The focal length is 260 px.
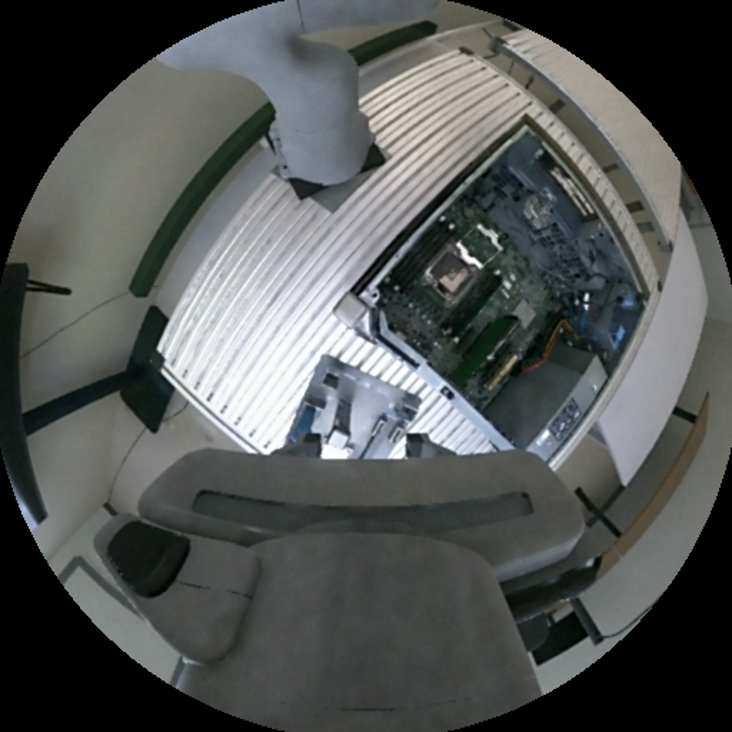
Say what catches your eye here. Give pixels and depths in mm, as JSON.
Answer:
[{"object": "white flat panel", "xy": [642, 392], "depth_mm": 517}]

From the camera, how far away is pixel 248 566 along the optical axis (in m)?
0.039

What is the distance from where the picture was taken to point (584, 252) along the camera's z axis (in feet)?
1.064

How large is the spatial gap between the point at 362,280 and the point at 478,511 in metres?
0.244

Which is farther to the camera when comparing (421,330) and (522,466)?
(421,330)

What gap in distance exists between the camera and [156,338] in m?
1.205

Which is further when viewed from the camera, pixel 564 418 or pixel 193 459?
pixel 564 418

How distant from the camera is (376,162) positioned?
1.166ft

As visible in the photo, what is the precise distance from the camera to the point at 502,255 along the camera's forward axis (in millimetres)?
405

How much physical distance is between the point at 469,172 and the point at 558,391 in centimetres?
35.3

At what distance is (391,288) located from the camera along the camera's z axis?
16.42 inches

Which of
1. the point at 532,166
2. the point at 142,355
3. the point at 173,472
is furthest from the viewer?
the point at 142,355

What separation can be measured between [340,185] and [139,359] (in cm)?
169.0

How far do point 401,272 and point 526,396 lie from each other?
314mm

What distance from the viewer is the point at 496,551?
6.2cm

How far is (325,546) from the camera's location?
45 mm

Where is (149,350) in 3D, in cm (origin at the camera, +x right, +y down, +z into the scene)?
(-136.2, -9.4, 122.1)

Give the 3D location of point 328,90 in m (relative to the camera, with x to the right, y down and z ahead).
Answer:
(-0.039, -0.287, 0.156)
